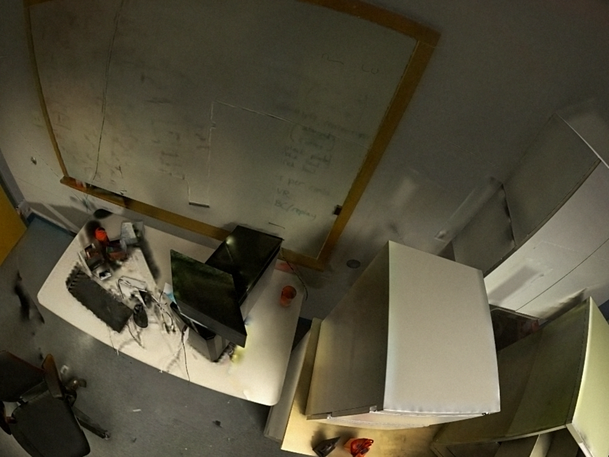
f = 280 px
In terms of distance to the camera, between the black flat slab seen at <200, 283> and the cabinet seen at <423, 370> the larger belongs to the black flat slab.
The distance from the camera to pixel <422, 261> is 30.6 inches.
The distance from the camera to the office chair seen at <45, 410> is 34.5 inches.
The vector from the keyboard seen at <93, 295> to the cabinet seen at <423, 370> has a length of 62.2 inches.
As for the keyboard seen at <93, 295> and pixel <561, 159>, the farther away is the keyboard seen at <93, 295>.
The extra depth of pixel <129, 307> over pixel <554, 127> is 23.1 inches.
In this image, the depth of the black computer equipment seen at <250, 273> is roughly 45.6 inches.
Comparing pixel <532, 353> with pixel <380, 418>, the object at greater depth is pixel <532, 353>.
